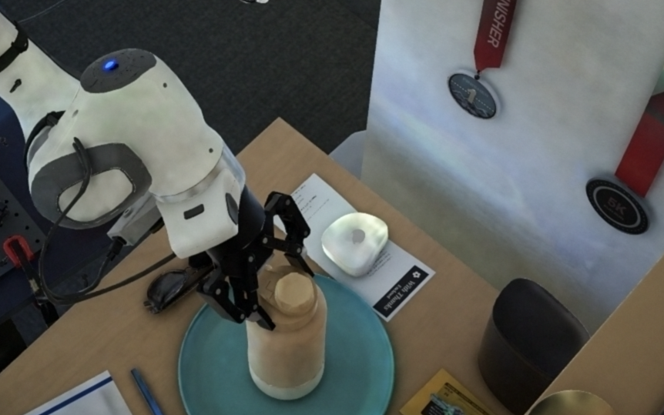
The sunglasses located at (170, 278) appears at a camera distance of 1.58 meters.
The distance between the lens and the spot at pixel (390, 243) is 1.62 meters.
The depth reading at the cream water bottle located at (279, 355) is 1.37 meters.
